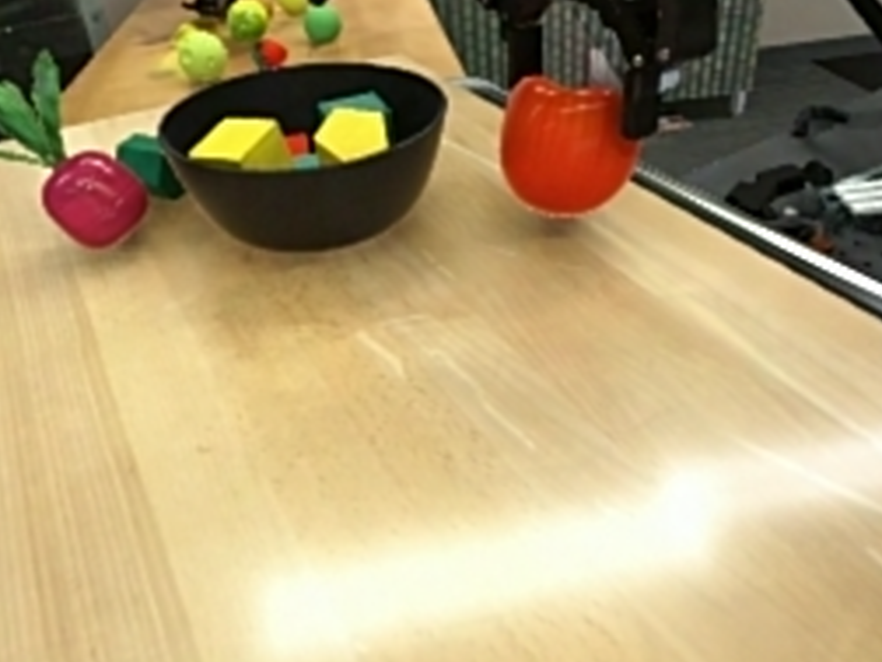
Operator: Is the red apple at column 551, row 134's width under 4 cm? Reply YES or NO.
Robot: NO.
